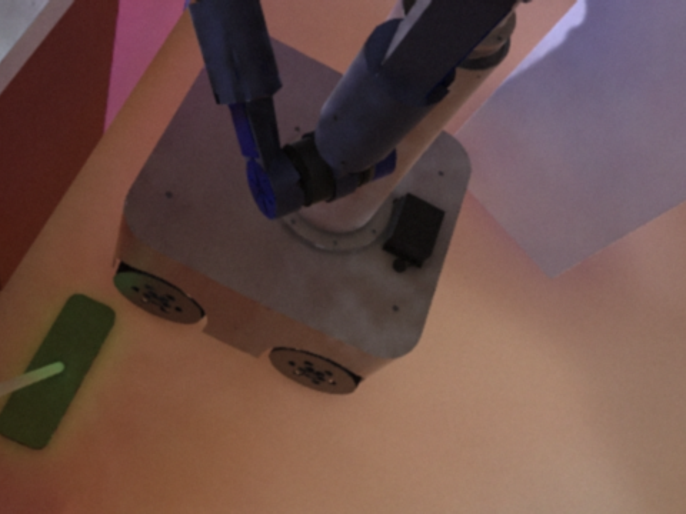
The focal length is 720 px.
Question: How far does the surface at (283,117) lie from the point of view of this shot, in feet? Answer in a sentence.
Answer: From the viewpoint of this photo, the surface at (283,117) is 4.6ft away.

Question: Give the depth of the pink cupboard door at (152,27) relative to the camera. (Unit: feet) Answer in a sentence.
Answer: The pink cupboard door at (152,27) appears at a camera distance of 4.8ft.

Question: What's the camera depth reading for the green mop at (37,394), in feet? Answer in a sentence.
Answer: The camera's distance to the green mop at (37,394) comes out to 4.4ft.

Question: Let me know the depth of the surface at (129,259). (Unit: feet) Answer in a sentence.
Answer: The photo places the surface at (129,259) at a depth of 4.3ft.

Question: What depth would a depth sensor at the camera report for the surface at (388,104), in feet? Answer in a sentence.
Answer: From the look of it, the surface at (388,104) is 1.8ft from the camera.

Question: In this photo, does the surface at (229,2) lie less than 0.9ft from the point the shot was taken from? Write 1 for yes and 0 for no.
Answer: 0

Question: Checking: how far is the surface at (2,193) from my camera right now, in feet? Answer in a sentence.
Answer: Seen from the camera, the surface at (2,193) lies at a depth of 3.5ft.

